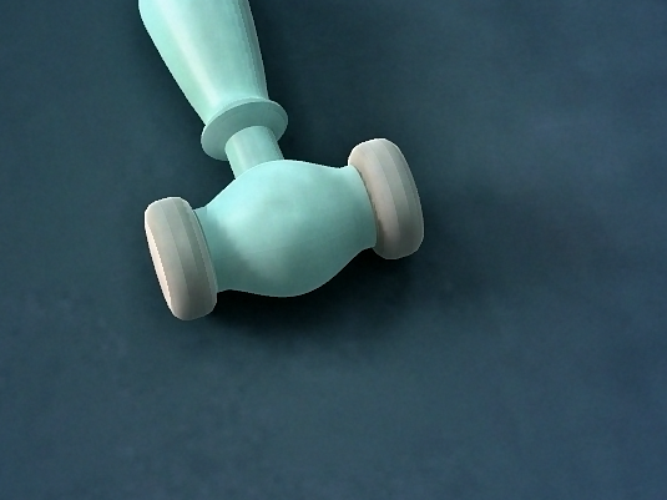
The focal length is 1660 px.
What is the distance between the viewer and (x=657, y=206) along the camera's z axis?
1.614 feet

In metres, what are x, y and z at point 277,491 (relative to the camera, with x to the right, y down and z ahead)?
(-0.015, 0.066, 0.449)

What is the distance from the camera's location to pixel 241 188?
45.5cm

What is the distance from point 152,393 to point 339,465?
0.185 ft

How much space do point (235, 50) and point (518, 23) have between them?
0.10 m

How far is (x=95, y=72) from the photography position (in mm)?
513

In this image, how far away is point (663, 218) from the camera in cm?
49.0

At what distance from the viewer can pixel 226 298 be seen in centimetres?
47.6

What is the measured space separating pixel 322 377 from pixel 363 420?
0.057 feet

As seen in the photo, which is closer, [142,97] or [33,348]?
[33,348]

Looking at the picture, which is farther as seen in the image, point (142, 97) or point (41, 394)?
point (142, 97)

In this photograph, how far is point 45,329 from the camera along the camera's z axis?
47.1cm

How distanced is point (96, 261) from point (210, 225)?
0.05 meters

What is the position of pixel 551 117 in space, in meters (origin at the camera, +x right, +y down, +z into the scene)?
(0.067, -0.040, 0.506)

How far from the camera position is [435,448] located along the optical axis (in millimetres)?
455

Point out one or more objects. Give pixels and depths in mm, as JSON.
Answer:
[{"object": "teal toy hammer", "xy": [286, 211], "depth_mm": 448}]

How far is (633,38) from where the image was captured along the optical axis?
521 millimetres

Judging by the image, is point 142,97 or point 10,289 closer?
point 10,289
